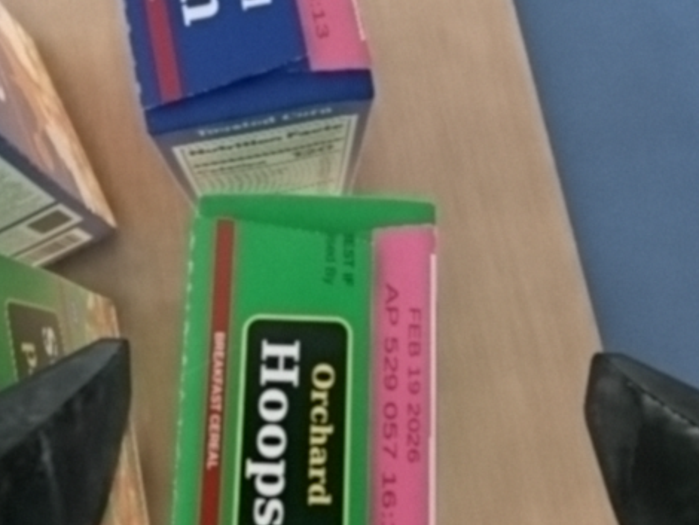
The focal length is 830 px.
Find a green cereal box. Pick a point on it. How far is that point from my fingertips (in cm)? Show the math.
Where the fingertips would meet: pixel (358, 384), depth ≈ 11.2 cm
Green cereal box: pixel (327, 478), depth ≈ 13.8 cm
Ahead = object depth - fingertip depth = 13.8 - 11.2 = 2.6 cm
Right of the fingertips ≈ -0.4 cm
Down from the fingertips ≈ 2.1 cm
Distance = √(ahead² + right² + down²) = √(2.6² + (-0.4)² + 2.1²) = 3.4 cm
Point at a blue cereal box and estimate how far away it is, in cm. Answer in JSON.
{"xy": [247, 119], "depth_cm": 15.5}
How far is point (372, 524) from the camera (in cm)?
13.8
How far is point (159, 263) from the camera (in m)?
0.266
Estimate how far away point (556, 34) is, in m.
0.331
